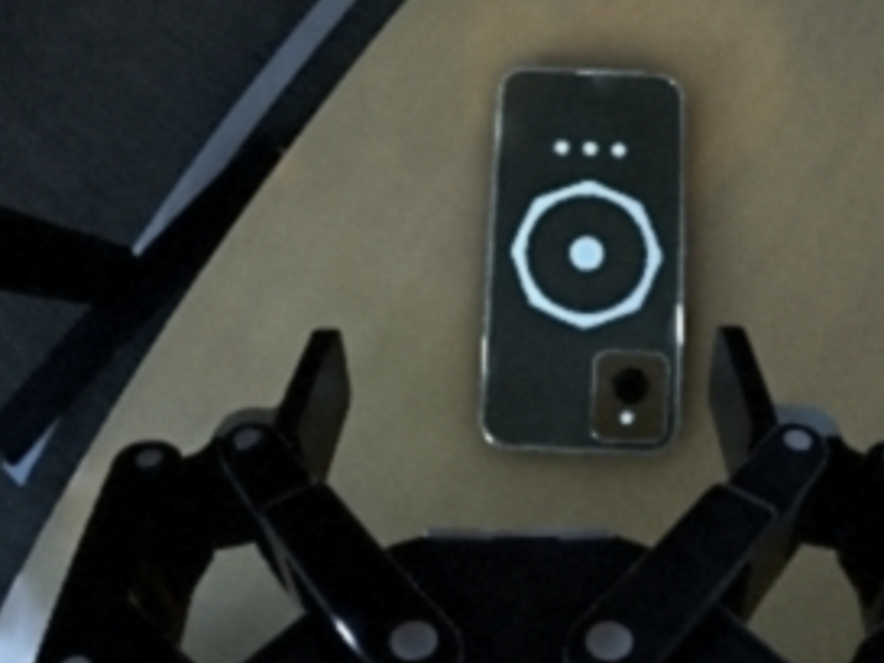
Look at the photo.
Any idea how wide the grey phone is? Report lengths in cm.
It measures about 7.3 cm.
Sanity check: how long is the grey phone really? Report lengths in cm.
I'd guess 14.7 cm.
